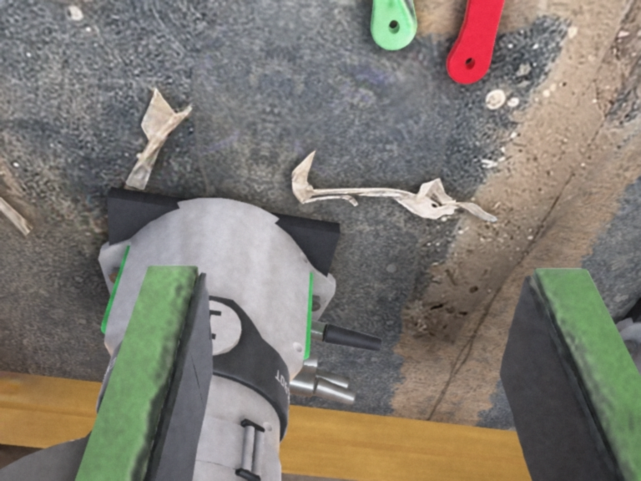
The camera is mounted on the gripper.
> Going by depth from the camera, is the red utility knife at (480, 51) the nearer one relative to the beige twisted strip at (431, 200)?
yes
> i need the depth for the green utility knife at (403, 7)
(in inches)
13.3 inches
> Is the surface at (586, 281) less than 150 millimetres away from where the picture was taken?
yes
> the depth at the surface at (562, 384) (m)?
0.070 metres
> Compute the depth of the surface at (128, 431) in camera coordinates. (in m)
0.062 metres
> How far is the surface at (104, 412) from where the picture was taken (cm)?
6.4 centimetres
